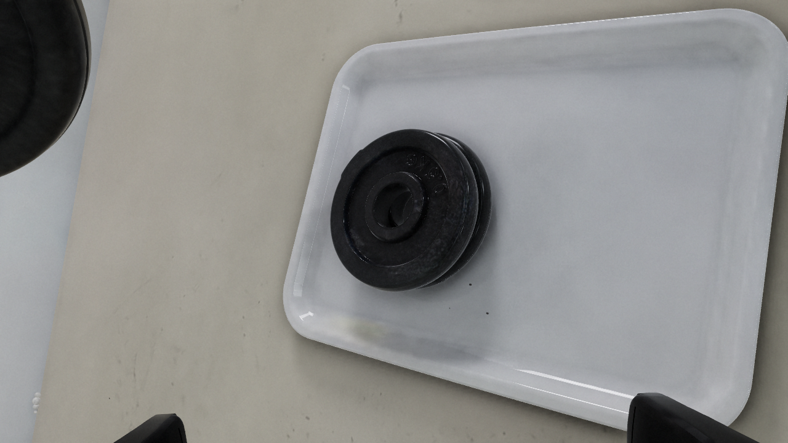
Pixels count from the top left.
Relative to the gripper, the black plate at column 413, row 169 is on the right.
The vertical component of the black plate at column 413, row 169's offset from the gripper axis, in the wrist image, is 1.4 inches up.
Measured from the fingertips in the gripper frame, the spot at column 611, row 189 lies 4.2 inches right, 1.1 inches up and 7.0 inches forward.
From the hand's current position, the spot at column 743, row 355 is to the right.
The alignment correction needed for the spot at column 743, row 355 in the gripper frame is 5.5 inches right and 1.2 inches down.
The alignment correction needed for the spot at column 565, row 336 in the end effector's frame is 3.3 inches right and 1.7 inches down.
